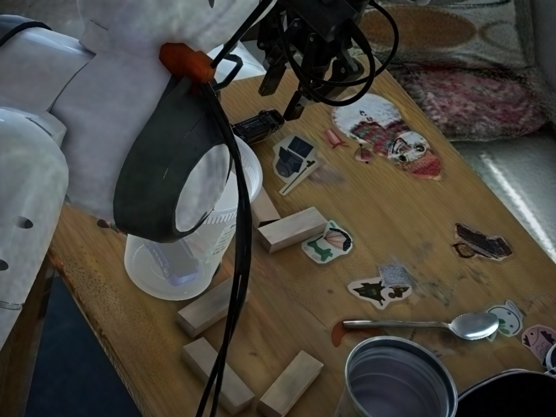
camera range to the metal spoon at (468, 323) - 4 feet
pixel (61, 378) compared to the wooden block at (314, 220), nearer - the wooden block at (314, 220)
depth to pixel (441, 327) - 4 feet
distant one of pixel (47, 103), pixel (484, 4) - pixel (484, 4)
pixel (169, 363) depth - 4 feet
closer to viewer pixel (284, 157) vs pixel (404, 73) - pixel (284, 157)
